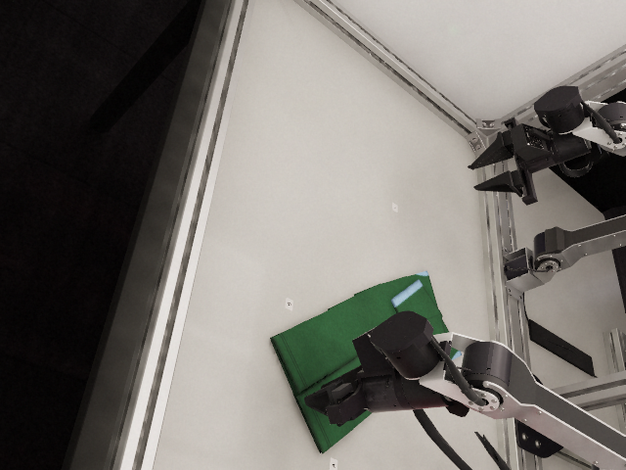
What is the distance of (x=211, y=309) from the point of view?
0.86 m

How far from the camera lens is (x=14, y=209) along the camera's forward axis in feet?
4.96

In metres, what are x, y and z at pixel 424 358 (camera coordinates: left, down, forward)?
(-0.124, 0.137, 0.703)

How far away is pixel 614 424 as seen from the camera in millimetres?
1508

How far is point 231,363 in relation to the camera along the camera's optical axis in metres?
0.84

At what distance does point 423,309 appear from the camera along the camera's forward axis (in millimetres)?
1153

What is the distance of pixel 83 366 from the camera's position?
4.844 feet

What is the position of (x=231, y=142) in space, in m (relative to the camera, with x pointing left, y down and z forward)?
(0.130, -0.147, 1.009)

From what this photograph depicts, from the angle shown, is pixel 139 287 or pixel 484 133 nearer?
pixel 139 287

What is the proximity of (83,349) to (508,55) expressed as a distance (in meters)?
1.18

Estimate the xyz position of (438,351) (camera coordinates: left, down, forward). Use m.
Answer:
(-0.138, 0.127, 0.697)

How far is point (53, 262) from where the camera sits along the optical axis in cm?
152.6

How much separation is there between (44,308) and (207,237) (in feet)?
2.48

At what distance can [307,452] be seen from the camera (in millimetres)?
871

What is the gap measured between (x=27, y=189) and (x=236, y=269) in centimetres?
88.5

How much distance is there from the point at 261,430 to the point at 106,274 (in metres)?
0.91

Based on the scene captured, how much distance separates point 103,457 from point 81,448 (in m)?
0.03

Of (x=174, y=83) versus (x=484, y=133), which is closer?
(x=484, y=133)

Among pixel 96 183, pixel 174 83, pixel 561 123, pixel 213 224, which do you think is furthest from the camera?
pixel 174 83

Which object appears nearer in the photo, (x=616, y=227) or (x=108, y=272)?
(x=616, y=227)

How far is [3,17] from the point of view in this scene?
170.1 cm

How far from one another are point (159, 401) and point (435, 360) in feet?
1.02

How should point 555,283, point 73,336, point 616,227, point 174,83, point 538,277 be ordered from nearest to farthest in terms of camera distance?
point 616,227
point 538,277
point 73,336
point 555,283
point 174,83
